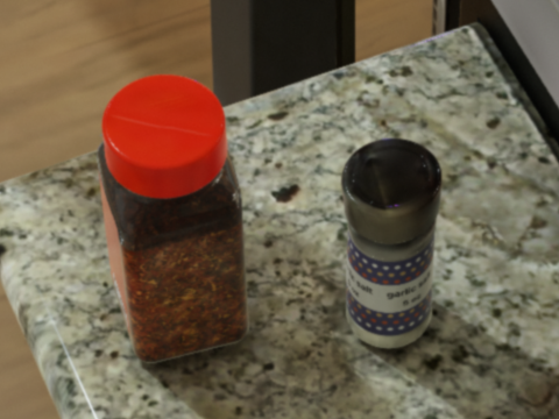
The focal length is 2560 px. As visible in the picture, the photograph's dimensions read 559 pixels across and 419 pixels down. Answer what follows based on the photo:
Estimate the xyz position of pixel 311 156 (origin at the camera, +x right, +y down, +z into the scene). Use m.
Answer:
(0.016, -0.027, 1.317)

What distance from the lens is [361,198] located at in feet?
3.801

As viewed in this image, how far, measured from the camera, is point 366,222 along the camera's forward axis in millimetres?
1161

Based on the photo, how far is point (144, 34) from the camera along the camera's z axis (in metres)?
2.499

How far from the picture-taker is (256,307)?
1261 millimetres

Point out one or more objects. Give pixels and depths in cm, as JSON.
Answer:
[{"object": "jar", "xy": [164, 292], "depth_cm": 119.5}]

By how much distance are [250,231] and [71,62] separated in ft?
3.985

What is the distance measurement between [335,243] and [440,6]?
0.207 m

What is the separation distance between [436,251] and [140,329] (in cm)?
16.2

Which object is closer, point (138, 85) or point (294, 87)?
point (138, 85)

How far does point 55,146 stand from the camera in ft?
7.930

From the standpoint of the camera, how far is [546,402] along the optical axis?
122.4 cm

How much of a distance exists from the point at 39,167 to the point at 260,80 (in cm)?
56.2

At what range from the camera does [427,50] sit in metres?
1.359

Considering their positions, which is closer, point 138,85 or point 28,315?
point 138,85

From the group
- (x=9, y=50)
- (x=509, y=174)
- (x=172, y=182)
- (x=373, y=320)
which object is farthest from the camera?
(x=9, y=50)

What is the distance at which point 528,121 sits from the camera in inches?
52.29

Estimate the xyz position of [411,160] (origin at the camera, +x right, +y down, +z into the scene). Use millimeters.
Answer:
(60, -23, 1172)
